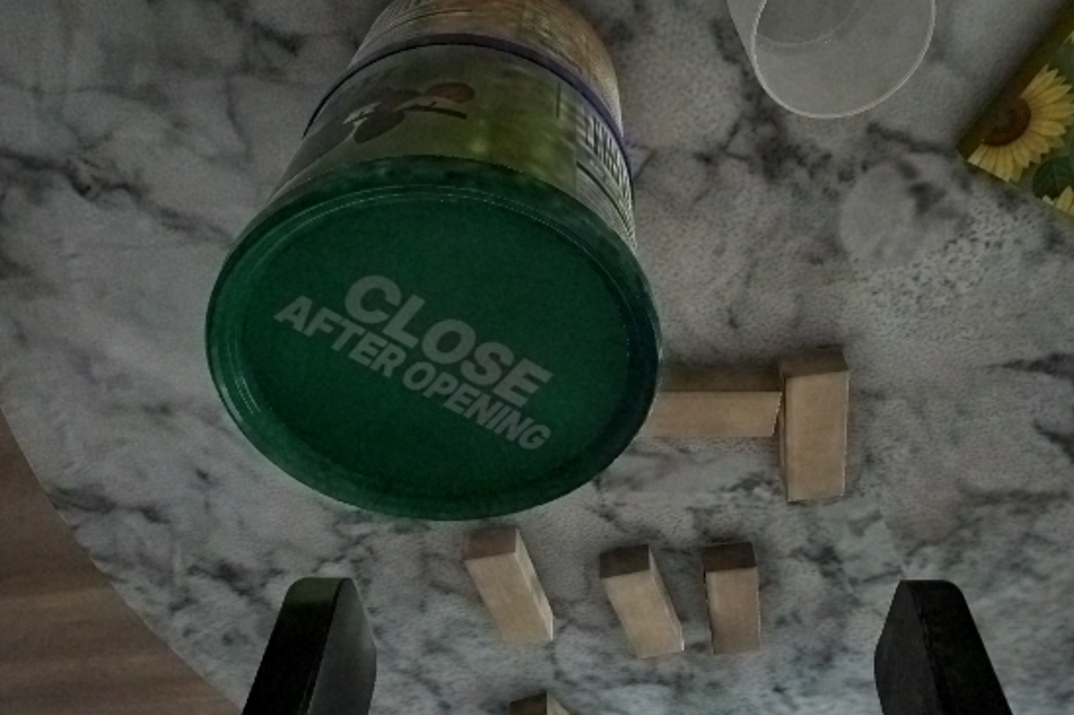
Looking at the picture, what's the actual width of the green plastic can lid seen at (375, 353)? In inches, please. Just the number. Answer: 3.3
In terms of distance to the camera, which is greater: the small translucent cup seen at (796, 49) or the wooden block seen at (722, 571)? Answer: wooden block
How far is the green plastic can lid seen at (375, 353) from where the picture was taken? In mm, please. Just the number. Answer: 160
